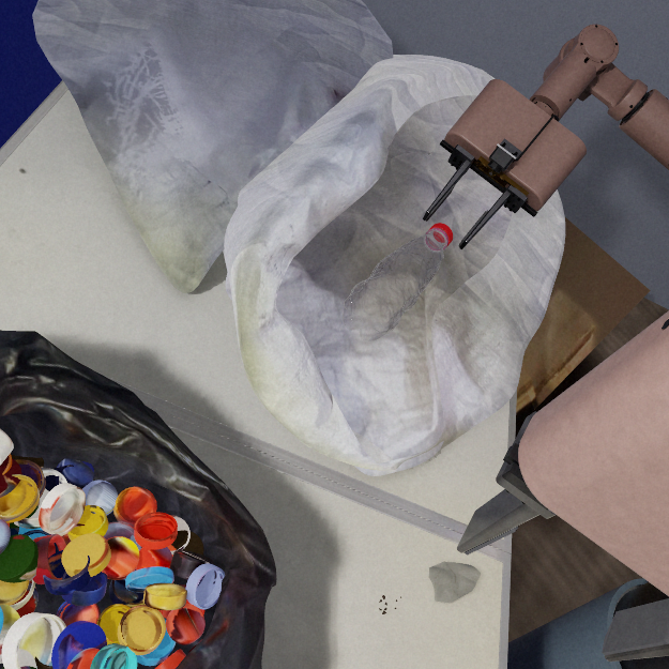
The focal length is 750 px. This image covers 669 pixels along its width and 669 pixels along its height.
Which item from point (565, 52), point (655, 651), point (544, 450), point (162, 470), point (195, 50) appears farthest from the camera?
point (565, 52)

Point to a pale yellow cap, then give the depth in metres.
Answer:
(73, 557), 0.457 metres

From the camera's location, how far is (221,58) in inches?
34.08

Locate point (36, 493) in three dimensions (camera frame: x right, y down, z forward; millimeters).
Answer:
(-181, 97, 459)

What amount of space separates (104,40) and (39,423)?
0.528m

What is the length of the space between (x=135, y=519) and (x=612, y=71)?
0.866m

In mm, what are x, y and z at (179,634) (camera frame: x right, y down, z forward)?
(-93, 180, 452)

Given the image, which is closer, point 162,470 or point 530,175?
point 162,470

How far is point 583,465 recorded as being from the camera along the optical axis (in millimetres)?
263

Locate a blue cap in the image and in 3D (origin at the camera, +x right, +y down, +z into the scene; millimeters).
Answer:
(79,629), at (-146, 169, 431)

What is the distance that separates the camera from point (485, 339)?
2.744ft

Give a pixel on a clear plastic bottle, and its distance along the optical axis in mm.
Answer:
(390,300), 773 mm

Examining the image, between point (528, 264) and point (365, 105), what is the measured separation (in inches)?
11.63

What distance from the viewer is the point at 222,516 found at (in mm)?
476

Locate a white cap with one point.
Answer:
(48, 513)

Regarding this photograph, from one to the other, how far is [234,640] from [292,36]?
77.2cm

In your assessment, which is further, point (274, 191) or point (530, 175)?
point (530, 175)

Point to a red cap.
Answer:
(150, 534)

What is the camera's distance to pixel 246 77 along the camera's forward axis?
2.837 feet

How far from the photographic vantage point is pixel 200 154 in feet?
2.524

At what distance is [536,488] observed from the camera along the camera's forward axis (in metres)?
0.290

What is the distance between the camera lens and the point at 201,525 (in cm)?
50.7
